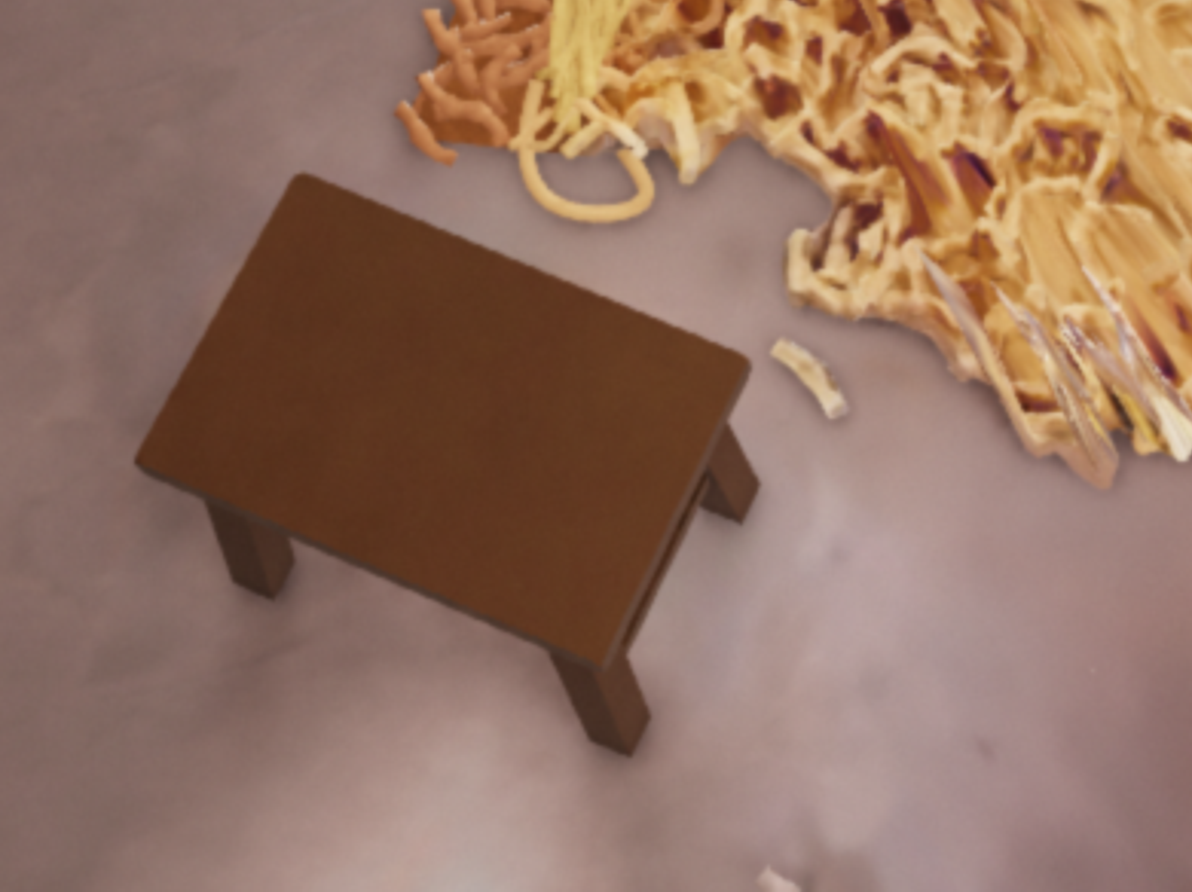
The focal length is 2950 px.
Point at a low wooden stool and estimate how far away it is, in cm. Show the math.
Pixel: (484, 438)
Endpoints: (201, 342), (678, 552)
Apparent span = √((678 - 201)² + (552 - 342)²) = 521 px
Actual span ≈ 30.8 cm
Depth = focal length · actual span / apparent span = 2950 · 30.8 / 521 = 174.4 cm
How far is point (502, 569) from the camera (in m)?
1.677
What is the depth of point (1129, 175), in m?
1.960
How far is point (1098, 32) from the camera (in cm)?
191.4
